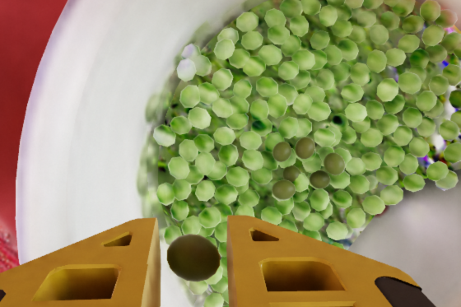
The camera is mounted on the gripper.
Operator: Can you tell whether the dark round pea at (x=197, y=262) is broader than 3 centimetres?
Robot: no
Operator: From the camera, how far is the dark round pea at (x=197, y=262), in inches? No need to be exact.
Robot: approx. 3 inches
